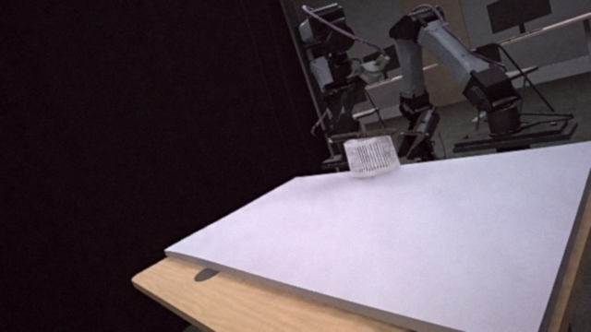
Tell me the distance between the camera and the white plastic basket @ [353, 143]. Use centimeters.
86.5
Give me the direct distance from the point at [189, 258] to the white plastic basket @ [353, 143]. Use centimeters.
47.8
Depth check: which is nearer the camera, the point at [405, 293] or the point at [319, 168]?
point at [405, 293]
